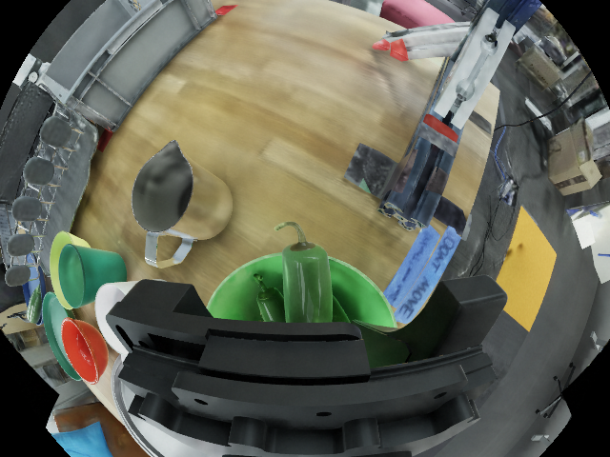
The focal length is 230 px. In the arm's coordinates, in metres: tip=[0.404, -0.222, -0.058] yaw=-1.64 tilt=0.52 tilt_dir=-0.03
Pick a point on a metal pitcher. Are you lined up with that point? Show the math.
Metal pitcher: at (169, 178)
Going straight down, the gripper lands at: (313, 313)
Gap right in the picture: about -0.146 m
Gap up in the picture: about 0.127 m
Picture right, in the arm's axes = (cos(yaw), sin(yaw)) = (cos(-1.64), sin(-1.64)) = (-0.069, -0.998)
Picture up, in the arm's axes = (-sin(yaw), cos(yaw)) = (0.998, -0.069)
Move = gap right * picture right + gap up * picture up = -0.146 * (-0.069, -0.998) + 0.127 * (0.998, -0.069) = (0.137, 0.137) m
Target = tip + move = (0.404, -0.222) + (0.137, 0.137) = (0.541, -0.085) m
Length of the move = sqrt(0.137^2 + 0.137^2) = 0.194 m
Lined up (within 0.02 m)? 0.194 >= 0.02, so no
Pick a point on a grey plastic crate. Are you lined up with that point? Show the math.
Grey plastic crate: at (133, 51)
Going straight down, the gripper lands at: (313, 313)
Gap right in the picture: about -0.264 m
Gap up in the picture: about 0.346 m
Picture right, in the arm's axes = (cos(yaw), sin(yaw)) = (cos(-1.64), sin(-1.64)) = (-0.069, -0.998)
Picture up, in the arm's axes = (-sin(yaw), cos(yaw)) = (0.998, -0.069)
Move = gap right * picture right + gap up * picture up = -0.264 * (-0.069, -0.998) + 0.346 * (0.998, -0.069) = (0.364, 0.240) m
Target = tip + move = (0.404, -0.222) + (0.364, 0.240) = (0.768, 0.018) m
Length of the move = sqrt(0.364^2 + 0.240^2) = 0.436 m
Lined up (within 0.02 m)? 0.436 >= 0.02, so no
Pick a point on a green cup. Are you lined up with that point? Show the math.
Green cup: at (100, 268)
Going straight down, the gripper lands at: (313, 313)
Gap right in the picture: about -0.245 m
Gap up in the picture: about 0.029 m
Picture right, in the arm's axes = (cos(yaw), sin(yaw)) = (cos(-1.64), sin(-1.64)) = (-0.069, -0.998)
Picture up, in the arm's axes = (-sin(yaw), cos(yaw)) = (0.998, -0.069)
Move = gap right * picture right + gap up * picture up = -0.245 * (-0.069, -0.998) + 0.029 * (0.998, -0.069) = (0.046, 0.243) m
Target = tip + move = (0.404, -0.222) + (0.046, 0.243) = (0.450, 0.021) m
Length of the move = sqrt(0.046^2 + 0.243^2) = 0.247 m
Lined up (within 0.02 m)? 0.247 >= 0.02, so no
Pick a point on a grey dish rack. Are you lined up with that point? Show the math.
Grey dish rack: at (69, 131)
Going straight down, the gripper lands at: (313, 313)
Gap right in the picture: about -0.337 m
Gap up in the picture: about 0.212 m
Picture right, in the arm's axes = (cos(yaw), sin(yaw)) = (cos(-1.64), sin(-1.64)) = (-0.069, -0.998)
Picture up, in the arm's axes = (-sin(yaw), cos(yaw)) = (0.998, -0.069)
Move = gap right * picture right + gap up * picture up = -0.337 * (-0.069, -0.998) + 0.212 * (0.998, -0.069) = (0.235, 0.322) m
Target = tip + move = (0.404, -0.222) + (0.235, 0.322) = (0.639, 0.100) m
Length of the move = sqrt(0.235^2 + 0.322^2) = 0.399 m
Lined up (within 0.02 m)? 0.399 >= 0.02, so no
